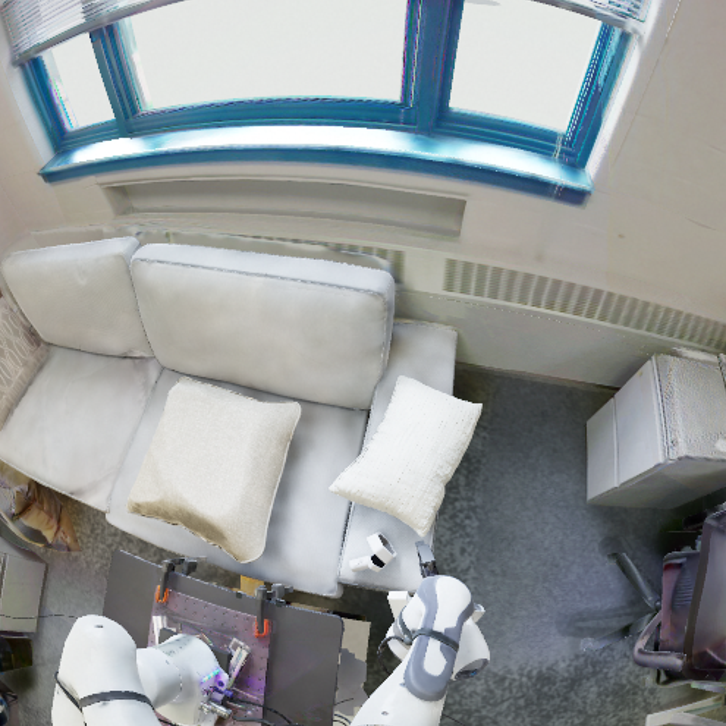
proximity winner the small cream pillow at (402, 489) vs the tan sack at (41, 509) = the small cream pillow
the small cream pillow at (402, 489) distance from the sofa back cushion at (335, 333) = 18.7 in
depth reading for the sofa back cushion at (335, 333) = 45.4 in
camera depth of point (25, 307) = 54.9 in
3D distance between the tan sack at (41, 509) and the beige pillow at (226, 439) = 46.3 in
point (143, 327) or the beige pillow at (226, 439) farther away = point (143, 327)
point (200, 308) z distance from camera = 47.3 in
distance point (295, 512) to point (272, 269) = 28.5 in
